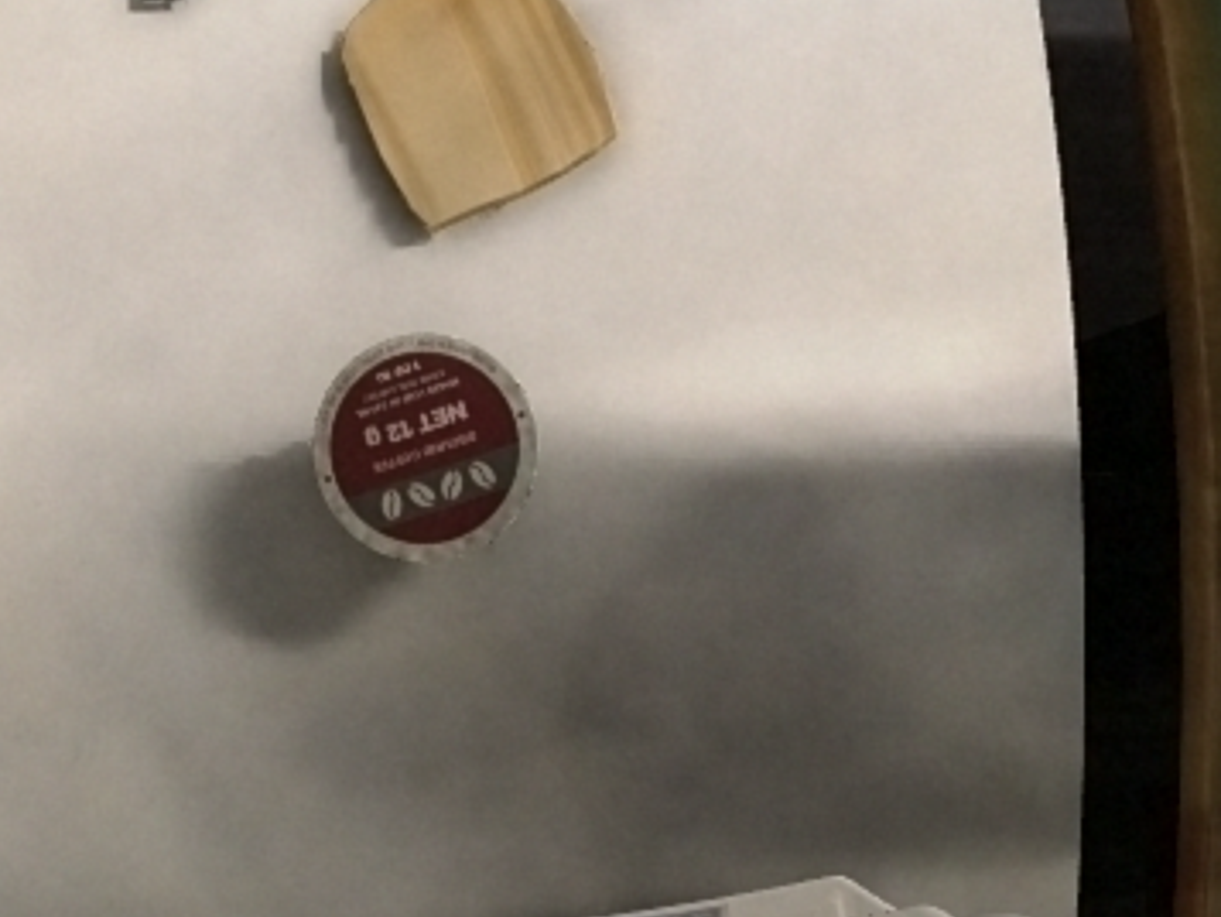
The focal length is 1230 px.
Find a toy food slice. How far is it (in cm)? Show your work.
Location: (483, 76)
Edges: (371, 133), (580, 28)
Size in pixels = sqrt((580 - 371)**2 + (133 - 28)**2) = 234 px
Physical size ~ 6.1 cm
Distance from the camera = focal length * physical size / size in pixels = 1230 * 6.1 / 234 = 32.1 cm
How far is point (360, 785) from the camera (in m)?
0.30
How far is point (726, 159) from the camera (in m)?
0.31
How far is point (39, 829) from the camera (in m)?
0.30
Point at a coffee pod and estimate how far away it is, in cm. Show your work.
Location: (418, 419)
Edges: (345, 368), (505, 528)
Size in pixels = sqrt((505 - 345)**2 + (528 - 368)**2) = 226 px
Physical size ~ 5.0 cm
Distance from the camera = focal length * physical size / size in pixels = 1230 * 5.0 / 226 = 27.2 cm
